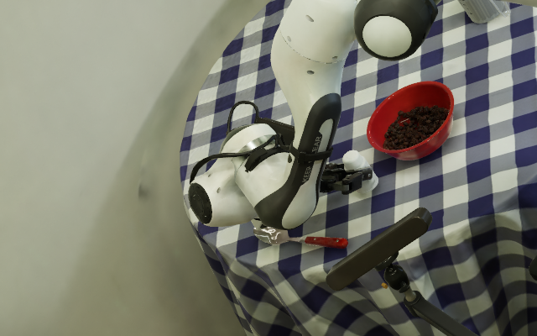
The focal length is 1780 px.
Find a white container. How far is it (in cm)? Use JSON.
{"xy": [351, 163], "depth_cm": 296.9}
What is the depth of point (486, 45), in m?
3.131
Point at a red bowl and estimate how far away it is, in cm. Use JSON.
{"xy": [417, 97], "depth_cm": 307.2}
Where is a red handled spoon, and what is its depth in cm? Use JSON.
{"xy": [272, 236], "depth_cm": 305.5}
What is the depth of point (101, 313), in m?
3.473
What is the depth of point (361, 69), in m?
3.264
